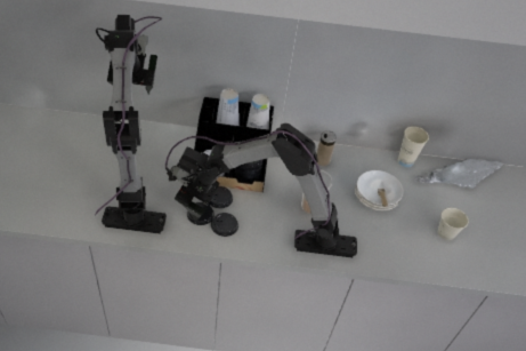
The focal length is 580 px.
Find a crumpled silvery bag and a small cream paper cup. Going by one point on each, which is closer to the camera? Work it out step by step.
Crumpled silvery bag: pixel (455, 174), depth ≈ 209.3 cm
Small cream paper cup: pixel (446, 224), depth ≈ 185.3 cm
Comparison: 185.3 < 209.3
Closer to the camera: small cream paper cup
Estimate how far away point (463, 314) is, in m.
2.090
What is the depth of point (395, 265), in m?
1.839
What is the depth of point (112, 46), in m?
1.536
